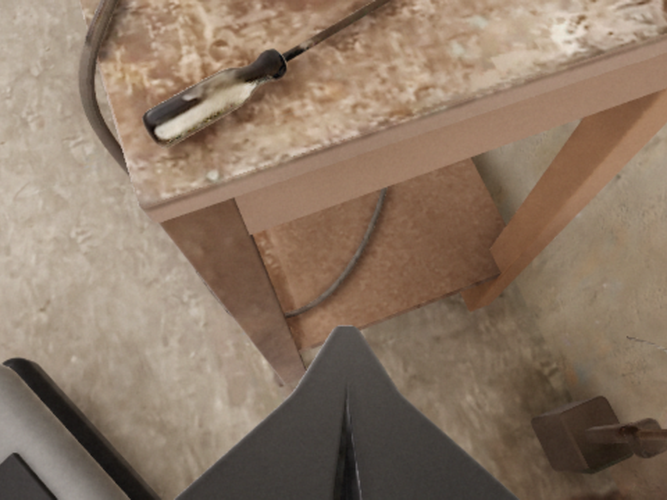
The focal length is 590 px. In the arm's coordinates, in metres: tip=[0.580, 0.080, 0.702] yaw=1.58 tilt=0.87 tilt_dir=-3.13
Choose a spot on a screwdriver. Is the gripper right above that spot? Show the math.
Screwdriver: at (206, 96)
Going straight down, the gripper lands at: (342, 441)
Offset right in the image ~ -0.061 m
Offset up in the image ~ 0.126 m
Image right, in the arm's axes = (cos(yaw), sin(yaw)) = (cos(1.58), sin(1.58)) = (-0.009, 1.000)
Image up, in the arm's axes = (-sin(yaw), cos(yaw)) = (-1.000, -0.009)
Move = offset right * image right + offset up * image up = -0.061 * (-0.009, 1.000) + 0.126 * (-1.000, -0.009) = (-0.125, -0.062) m
Target = tip + move = (0.580, 0.080) + (-0.125, -0.062) = (0.455, 0.018) m
Distance to move = sqrt((-0.125)**2 + (-0.062)**2) = 0.140 m
Lined up (within 0.02 m)? 0.140 >= 0.02, so no
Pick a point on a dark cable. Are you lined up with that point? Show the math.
Dark cable: at (84, 77)
Going straight down, the gripper lands at: (342, 441)
Offset right in the image ~ -0.126 m
Offset up in the image ~ 0.149 m
Image right, in the arm's axes = (cos(yaw), sin(yaw)) = (cos(1.58), sin(1.58)) = (-0.009, 1.000)
Image up, in the arm's axes = (-sin(yaw), cos(yaw)) = (-1.000, -0.009)
Move = offset right * image right + offset up * image up = -0.126 * (-0.009, 1.000) + 0.149 * (-1.000, -0.009) = (-0.148, -0.127) m
Target = tip + move = (0.580, 0.080) + (-0.148, -0.127) = (0.432, -0.047) m
Distance to move = sqrt((-0.148)**2 + (-0.127)**2) = 0.195 m
Lined up (within 0.02 m)? 0.195 >= 0.02, so no
